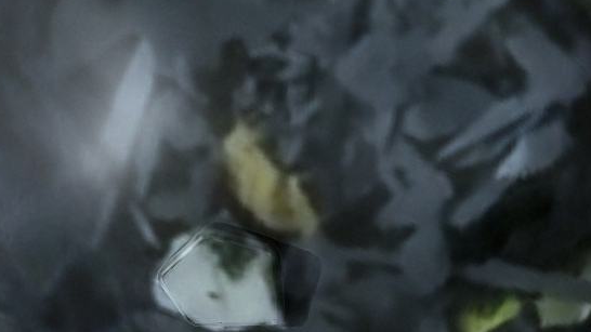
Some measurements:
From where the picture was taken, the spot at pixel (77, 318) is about 11.3 centimetres away.
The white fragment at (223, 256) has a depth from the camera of 9.9 centimetres.
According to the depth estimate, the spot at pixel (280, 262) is 10.0 centimetres from the camera.
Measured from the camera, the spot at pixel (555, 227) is 9.7 centimetres away.
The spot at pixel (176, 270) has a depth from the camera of 10.0 centimetres.
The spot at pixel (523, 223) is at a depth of 9.6 centimetres.
